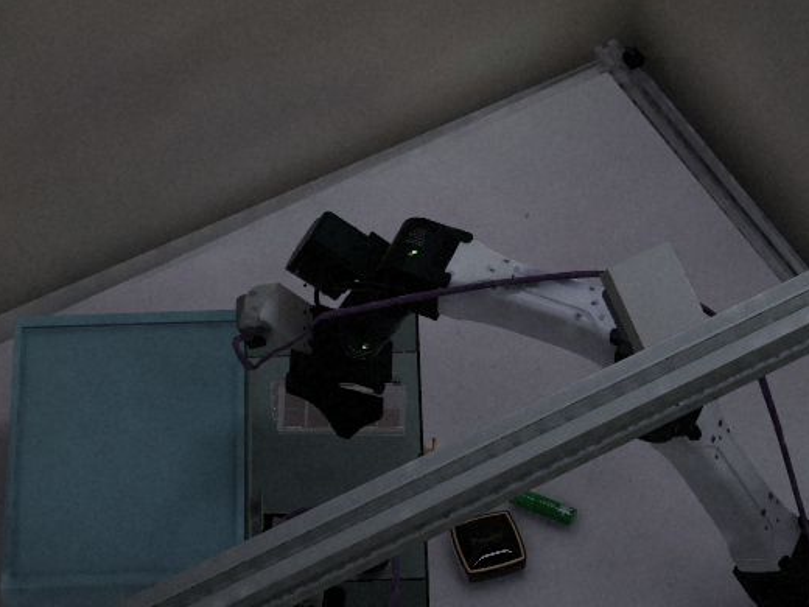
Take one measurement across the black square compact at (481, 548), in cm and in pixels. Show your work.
Physical size ≈ 7.0 cm
Opposite edges: (456, 557), (521, 535)
Size in the image = √((521 - 456)² + (557 - 535)²) = 69 px
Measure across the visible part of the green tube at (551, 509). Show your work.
Physical size ≈ 4.4 cm
Opposite edges: (535, 503), (575, 519)
Size in the image = √((575 - 535)² + (519 - 503)²) = 43 px
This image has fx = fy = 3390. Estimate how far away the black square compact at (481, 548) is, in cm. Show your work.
Distance from the camera = focal length × physical size / size in the image = 3390 × 7.0 / 69 = 343.9 cm
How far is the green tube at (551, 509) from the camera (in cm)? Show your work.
Distance from the camera = focal length × physical size / size in the image = 3390 × 4.4 / 43 = 346.9 cm
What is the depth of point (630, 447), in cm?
350.5
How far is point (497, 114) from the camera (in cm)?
379.9
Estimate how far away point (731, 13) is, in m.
3.622
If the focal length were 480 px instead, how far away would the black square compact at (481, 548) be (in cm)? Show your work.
Distance from the camera = focal length × physical size / size in the image = 480 × 7.0 / 69 = 48.7 cm
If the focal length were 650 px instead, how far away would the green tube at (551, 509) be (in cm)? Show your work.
Distance from the camera = focal length × physical size / size in the image = 650 × 4.4 / 43 = 66.5 cm
